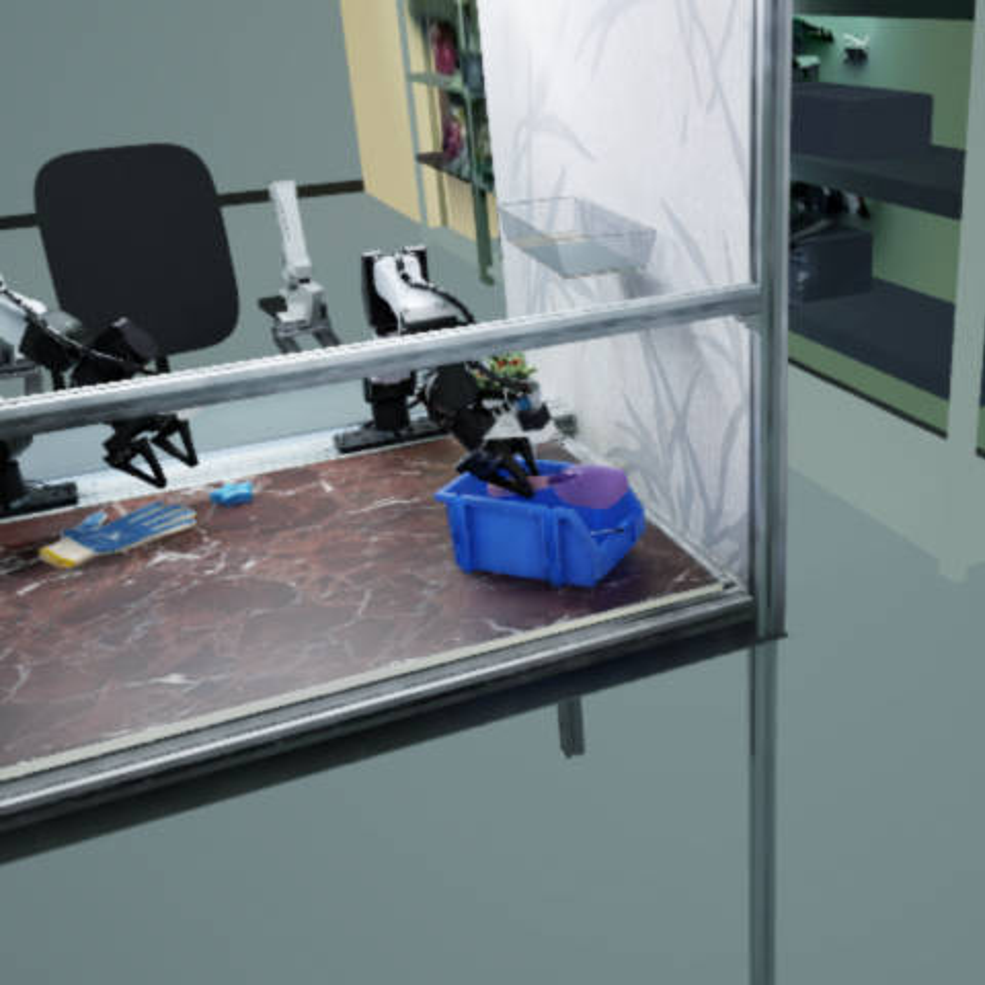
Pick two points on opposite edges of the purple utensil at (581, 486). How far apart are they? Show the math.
Physical span: about 13.3 cm
Opposite edges: (532, 486), (627, 486)
Span in the image = 627 - 532 = 95 px
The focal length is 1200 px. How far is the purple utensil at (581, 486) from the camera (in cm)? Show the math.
Depth = focal length * physical span / span in the image = 1200 * 13.3 / 95 = 168.0 cm
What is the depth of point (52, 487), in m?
1.860
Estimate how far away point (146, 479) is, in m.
1.768
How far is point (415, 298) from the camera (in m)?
1.612
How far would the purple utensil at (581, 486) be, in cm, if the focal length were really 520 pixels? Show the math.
Depth = focal length * physical span / span in the image = 520 * 13.3 / 95 = 72.8 cm
